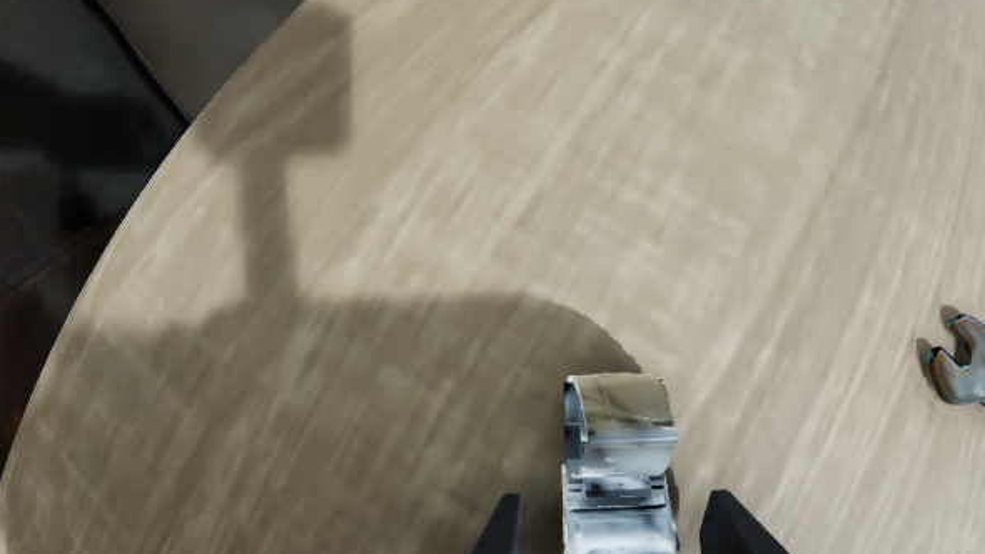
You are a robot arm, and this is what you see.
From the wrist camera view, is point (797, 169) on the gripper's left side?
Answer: No
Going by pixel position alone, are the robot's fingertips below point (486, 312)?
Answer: Yes.
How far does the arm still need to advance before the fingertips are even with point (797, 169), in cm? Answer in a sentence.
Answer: To be level with point (797, 169), the gripper must still advance 6.9 centimeters.
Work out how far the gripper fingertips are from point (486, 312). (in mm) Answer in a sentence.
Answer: Measured from the fingertips, point (486, 312) is 52 millimeters away.
